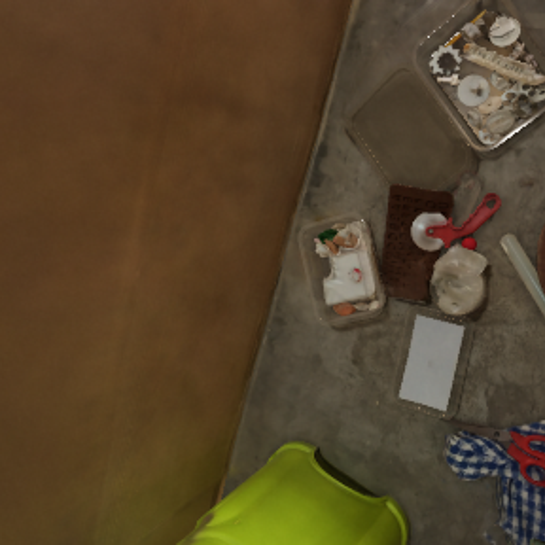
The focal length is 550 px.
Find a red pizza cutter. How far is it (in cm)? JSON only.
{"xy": [439, 233], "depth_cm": 97.9}
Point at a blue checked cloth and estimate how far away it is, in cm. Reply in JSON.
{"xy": [536, 513], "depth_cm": 91.4}
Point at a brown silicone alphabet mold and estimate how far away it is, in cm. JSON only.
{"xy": [415, 271], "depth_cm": 99.3}
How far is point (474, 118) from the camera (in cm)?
92.7
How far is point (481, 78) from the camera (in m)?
0.943
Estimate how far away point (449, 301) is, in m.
0.936
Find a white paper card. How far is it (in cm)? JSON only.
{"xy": [432, 339], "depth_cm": 100.4}
